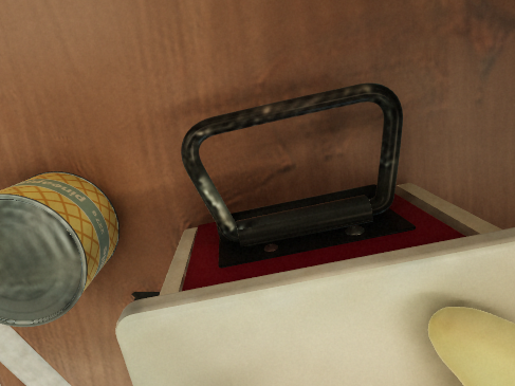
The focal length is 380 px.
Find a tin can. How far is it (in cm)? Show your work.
Position in the image: (37, 230)
Edge pixels: (7, 187), (59, 317)
Apparent size = √((59 − 7)² + (317 − 187)²) = 140 px
True size ≈ 6.5 cm
Distance from the camera = focal length × true size / apparent size = 380 × 6.5 / 140 = 17.6 cm
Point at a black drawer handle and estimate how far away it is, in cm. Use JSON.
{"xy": [272, 227], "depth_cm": 17.1}
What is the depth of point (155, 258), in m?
0.23
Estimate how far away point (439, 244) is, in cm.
12.6
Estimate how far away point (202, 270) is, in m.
0.16
